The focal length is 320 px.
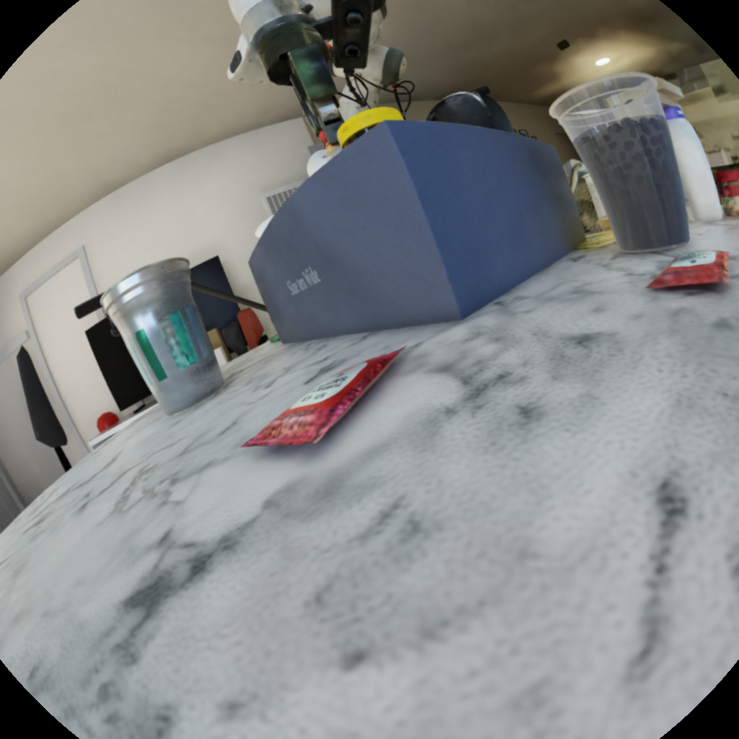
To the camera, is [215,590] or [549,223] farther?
[549,223]

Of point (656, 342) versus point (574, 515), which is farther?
point (656, 342)

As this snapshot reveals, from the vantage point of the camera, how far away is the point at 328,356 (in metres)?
0.22

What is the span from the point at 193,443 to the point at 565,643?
16.7 centimetres

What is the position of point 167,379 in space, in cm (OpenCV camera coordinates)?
(-16.7, 0.8, 23.2)

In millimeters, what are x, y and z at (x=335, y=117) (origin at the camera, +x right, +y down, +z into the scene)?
(-32, -243, 245)

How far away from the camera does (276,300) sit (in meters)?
0.35

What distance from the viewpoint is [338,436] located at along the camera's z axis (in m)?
0.10

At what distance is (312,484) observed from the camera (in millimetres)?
75

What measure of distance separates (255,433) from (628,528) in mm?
126

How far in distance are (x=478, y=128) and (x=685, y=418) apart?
0.22 metres

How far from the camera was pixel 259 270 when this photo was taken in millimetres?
346

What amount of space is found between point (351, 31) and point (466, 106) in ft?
0.71

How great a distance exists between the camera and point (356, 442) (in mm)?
88

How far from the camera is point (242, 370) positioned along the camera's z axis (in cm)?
33.6

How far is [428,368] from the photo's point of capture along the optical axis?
0.397ft

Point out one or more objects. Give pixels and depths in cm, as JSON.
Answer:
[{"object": "red ketchup packet", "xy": [302, 429], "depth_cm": 9.5}, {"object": "clear cup", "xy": [602, 109], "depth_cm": 11.9}, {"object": "small red packet", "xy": [711, 273], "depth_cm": 7.2}, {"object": "blue shoe box", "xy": [439, 257], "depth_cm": 15.8}]

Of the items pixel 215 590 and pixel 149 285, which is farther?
pixel 149 285
